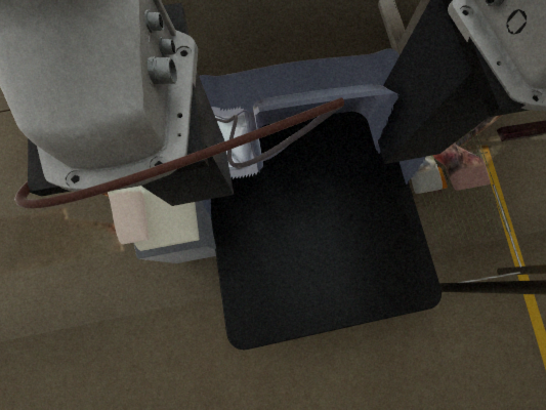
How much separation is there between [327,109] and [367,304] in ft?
2.265

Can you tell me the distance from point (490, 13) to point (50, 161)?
1.661ft

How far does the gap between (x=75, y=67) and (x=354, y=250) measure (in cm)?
76.0

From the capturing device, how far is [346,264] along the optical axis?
823 mm

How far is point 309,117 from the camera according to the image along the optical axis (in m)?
0.254

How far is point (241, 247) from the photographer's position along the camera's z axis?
84.3 cm

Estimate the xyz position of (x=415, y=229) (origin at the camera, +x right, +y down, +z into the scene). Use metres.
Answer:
(0.433, 0.074, 0.843)

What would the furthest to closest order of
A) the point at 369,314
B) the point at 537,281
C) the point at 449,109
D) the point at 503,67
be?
1. the point at 369,314
2. the point at 537,281
3. the point at 449,109
4. the point at 503,67

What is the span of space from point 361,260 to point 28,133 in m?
0.769

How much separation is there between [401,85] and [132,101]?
1.560 ft

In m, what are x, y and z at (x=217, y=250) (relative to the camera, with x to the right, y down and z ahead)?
(-0.157, 0.133, 0.843)

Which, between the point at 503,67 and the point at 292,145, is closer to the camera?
the point at 503,67

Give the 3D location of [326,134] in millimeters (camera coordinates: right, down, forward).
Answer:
(175, -227, 924)

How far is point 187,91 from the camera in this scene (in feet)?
1.029

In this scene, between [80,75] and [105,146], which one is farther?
[105,146]

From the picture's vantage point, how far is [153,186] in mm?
531

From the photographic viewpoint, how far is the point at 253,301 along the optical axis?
2.646 feet

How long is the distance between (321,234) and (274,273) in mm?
179

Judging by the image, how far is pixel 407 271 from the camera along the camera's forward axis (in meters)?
0.814

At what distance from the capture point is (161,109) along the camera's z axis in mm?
292

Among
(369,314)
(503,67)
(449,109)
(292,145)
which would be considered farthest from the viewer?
(292,145)

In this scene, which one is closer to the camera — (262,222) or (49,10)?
(49,10)

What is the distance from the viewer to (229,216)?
866mm
